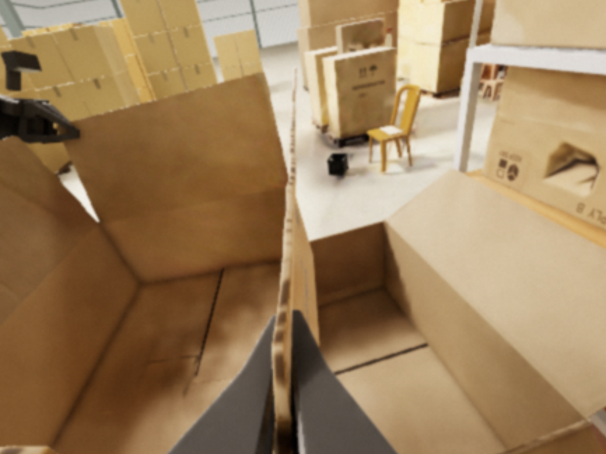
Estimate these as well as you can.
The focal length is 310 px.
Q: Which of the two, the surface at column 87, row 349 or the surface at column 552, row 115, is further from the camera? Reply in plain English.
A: The surface at column 552, row 115 lies farther out.
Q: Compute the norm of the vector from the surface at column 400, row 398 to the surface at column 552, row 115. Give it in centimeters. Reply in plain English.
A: They're about 66.1 cm apart.
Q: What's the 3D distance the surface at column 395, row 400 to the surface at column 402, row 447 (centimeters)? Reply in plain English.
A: Estimated: 9.0 cm.
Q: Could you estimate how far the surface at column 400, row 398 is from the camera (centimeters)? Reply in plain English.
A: 71.2 cm or so.
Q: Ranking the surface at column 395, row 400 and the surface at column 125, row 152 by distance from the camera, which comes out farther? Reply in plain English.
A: The surface at column 395, row 400, I'd say.
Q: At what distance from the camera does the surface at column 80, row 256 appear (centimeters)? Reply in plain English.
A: The depth is 50.1 cm.
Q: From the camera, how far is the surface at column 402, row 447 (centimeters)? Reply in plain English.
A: Its depth is about 63.8 cm.
